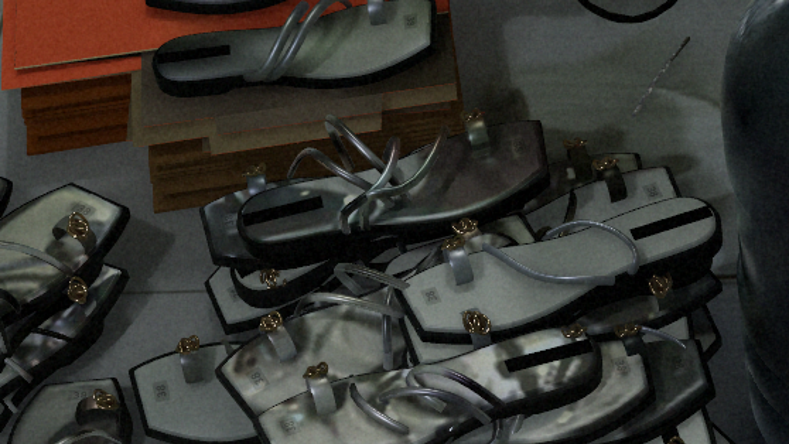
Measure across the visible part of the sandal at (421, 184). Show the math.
Physical size ~ 25.2 cm
Endpoints: (244, 246), (544, 142)
Size in the image = sqrt((544 - 244)**2 + (246 - 142)**2) = 318 px
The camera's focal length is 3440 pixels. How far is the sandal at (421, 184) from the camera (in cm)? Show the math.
Distance = focal length * physical size / size in the image = 3440 * 25.2 / 318 = 272.6 cm
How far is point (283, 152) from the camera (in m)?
2.840
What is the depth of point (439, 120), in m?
2.835
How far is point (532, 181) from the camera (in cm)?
272.2
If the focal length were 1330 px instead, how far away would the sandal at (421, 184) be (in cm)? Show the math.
Distance = focal length * physical size / size in the image = 1330 * 25.2 / 318 = 105.4 cm
